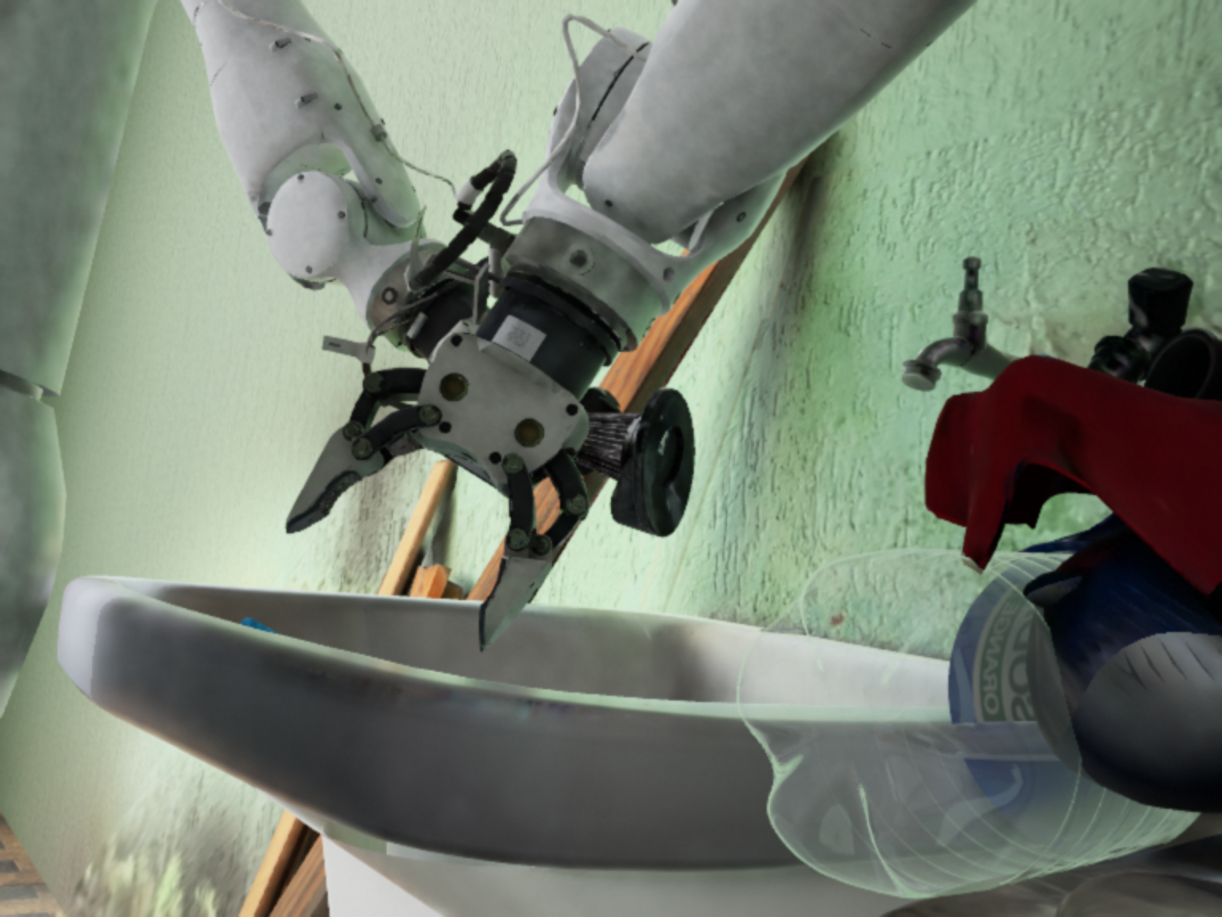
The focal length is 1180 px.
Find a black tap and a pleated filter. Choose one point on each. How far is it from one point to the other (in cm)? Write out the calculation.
Black tap: at (1162, 311), depth ~ 58.1 cm
Pleated filter: at (649, 457), depth ~ 73.0 cm
Gap in the image plane ~ 25.8 cm
Depth gap = 73.0 - 58.1 = 14.9 cm
Distance = sqrt(gap in the image plane**2 + depth gap**2) = sqrt(25.8**2 + 14.9**2) = 29.8 cm
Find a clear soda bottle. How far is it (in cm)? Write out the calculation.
Location: (944, 769)
Edges: (929, 549), (1008, 883)
Size in the image = sqrt((1008 - 929)**2 + (883 - 549)**2) = 343 px
Actual size ~ 8.3 cm
Depth = focal length * actual size / size in the image = 1180 * 8.3 / 343 = 28.6 cm
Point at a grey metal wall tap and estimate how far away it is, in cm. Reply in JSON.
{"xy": [969, 320], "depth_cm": 66.1}
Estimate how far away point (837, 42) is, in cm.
43.1
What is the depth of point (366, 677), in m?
0.331
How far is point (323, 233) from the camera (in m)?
0.813
